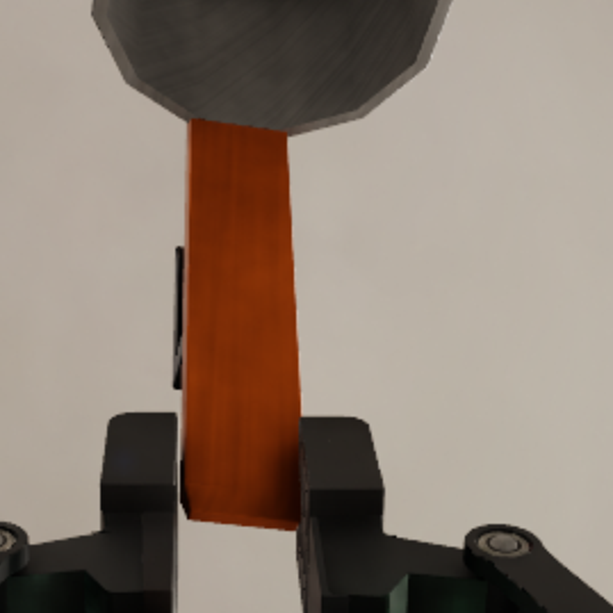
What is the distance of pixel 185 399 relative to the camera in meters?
0.169

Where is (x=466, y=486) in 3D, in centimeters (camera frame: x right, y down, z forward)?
(7.9, 9.0, 73.6)

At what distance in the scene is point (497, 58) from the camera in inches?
33.40

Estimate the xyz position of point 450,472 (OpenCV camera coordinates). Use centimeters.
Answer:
(7.1, 8.3, 73.6)

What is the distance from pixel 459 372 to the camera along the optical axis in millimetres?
760

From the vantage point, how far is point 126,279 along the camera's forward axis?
715mm

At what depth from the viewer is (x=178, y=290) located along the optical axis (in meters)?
0.191

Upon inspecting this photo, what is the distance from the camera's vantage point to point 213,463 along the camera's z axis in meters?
0.164

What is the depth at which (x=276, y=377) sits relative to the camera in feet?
0.572

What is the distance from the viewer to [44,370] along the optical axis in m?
0.683

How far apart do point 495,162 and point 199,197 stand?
0.642 meters

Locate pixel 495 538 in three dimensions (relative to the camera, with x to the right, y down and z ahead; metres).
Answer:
(0.018, 0.022, 0.142)

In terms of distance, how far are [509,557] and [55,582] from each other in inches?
1.70

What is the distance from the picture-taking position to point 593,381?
2.578 ft
